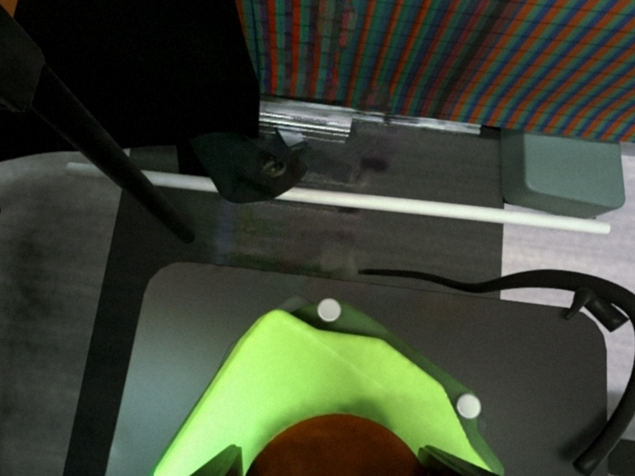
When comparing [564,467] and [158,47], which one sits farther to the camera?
[158,47]

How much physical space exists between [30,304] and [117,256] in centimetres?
22.0

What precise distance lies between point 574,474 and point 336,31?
28.74 inches

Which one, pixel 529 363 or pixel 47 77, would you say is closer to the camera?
pixel 529 363

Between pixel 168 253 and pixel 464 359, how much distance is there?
37.16 inches

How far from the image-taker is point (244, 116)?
3.381 feet

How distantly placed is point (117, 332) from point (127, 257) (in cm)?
17.3

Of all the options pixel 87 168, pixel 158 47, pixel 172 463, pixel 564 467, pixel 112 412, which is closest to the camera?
pixel 172 463

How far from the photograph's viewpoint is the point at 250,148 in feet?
3.511

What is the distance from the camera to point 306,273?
1.113 metres

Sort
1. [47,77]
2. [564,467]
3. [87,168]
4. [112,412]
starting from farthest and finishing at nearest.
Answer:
1. [87,168]
2. [112,412]
3. [47,77]
4. [564,467]

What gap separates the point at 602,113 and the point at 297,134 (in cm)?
61.7

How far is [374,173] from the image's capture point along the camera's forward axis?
1.172 metres

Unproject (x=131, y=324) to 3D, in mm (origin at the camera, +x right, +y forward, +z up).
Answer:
(-423, 1064, -196)

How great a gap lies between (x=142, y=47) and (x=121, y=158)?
9.07 inches

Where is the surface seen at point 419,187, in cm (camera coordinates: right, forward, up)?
(24.3, 117.2, 12.2)

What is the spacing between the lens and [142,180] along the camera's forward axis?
69.9cm

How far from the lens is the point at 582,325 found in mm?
267

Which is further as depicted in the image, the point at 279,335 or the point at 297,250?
the point at 297,250

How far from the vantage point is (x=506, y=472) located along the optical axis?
0.817 ft

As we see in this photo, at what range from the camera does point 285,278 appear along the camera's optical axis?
0.262 metres

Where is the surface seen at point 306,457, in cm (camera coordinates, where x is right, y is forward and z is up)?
(-0.2, 9.7, -4.4)

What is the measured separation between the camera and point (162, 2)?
2.145ft
